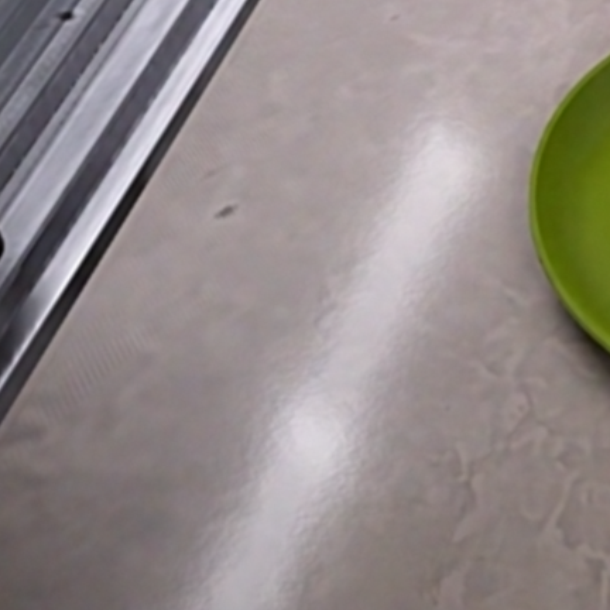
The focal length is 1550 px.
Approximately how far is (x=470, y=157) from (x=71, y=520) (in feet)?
0.525

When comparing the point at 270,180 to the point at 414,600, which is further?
the point at 270,180

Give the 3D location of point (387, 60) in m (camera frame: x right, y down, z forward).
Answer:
(0.026, -0.078, 0.496)

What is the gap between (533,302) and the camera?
0.427m

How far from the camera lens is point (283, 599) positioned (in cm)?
38.2

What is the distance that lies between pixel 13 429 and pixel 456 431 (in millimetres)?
122

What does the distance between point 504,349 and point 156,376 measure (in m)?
0.096

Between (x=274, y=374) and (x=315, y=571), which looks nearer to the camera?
(x=315, y=571)

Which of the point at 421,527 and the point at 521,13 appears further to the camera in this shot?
the point at 521,13

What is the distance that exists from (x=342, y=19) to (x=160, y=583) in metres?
0.209

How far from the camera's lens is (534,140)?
0.464 m

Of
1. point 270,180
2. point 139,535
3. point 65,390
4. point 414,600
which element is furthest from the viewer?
point 270,180

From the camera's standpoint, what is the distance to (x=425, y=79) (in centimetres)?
48.8

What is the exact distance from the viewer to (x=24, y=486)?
41.6 centimetres

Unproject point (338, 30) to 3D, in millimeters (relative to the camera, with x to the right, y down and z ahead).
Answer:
(11, -90, 508)

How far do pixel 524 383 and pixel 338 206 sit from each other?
85mm

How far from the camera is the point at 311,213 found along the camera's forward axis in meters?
0.460

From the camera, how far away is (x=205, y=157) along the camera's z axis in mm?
482

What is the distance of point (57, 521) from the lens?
407mm

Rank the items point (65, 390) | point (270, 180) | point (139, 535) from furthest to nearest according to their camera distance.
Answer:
point (270, 180), point (65, 390), point (139, 535)

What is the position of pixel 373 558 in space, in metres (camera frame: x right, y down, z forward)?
(0.017, 0.063, 0.385)

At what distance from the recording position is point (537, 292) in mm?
428

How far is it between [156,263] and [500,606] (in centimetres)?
15.1
